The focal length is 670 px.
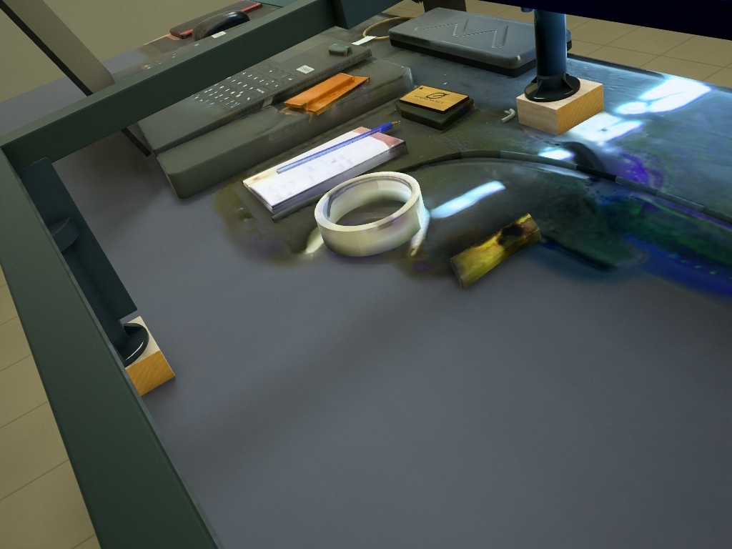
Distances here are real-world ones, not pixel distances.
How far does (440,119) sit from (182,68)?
0.315 m

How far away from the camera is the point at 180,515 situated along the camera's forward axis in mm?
140

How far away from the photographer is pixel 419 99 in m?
0.710

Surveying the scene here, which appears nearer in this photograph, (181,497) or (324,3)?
(181,497)

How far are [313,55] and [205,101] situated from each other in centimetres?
14.7

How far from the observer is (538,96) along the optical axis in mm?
606

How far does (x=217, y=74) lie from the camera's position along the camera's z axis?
43.1 cm

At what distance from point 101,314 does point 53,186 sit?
0.089 metres

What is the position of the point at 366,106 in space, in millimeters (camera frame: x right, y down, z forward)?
(0, -187, 749)

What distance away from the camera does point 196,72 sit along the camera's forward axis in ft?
1.387

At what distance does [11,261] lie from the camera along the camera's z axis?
0.254 meters

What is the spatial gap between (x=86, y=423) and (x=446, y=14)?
0.830 metres

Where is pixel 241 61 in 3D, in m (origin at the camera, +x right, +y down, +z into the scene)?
(-0.081, -0.138, 0.438)

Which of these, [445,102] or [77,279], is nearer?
[77,279]

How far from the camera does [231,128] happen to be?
74.2 cm

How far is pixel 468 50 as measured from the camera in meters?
0.767

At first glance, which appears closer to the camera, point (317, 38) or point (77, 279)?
point (77, 279)
